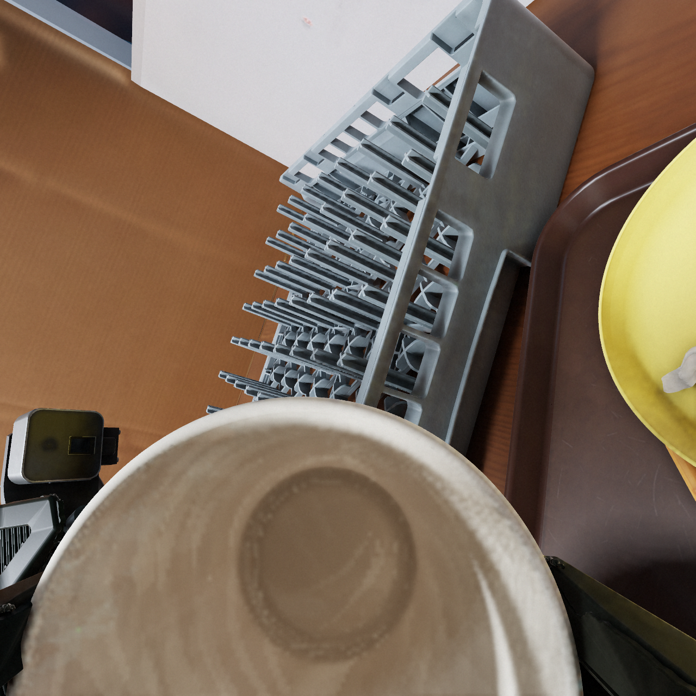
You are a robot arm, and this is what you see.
[INFO] range to the grey dishwasher rack seen at (448, 120) (cm): 27.3
[INFO] viewer distance to the surface at (123, 464) (cm): 77.6
[INFO] distance from camera to the surface at (224, 56) (cm): 62.9
[INFO] range to the surface at (597, 498) (cm): 21.8
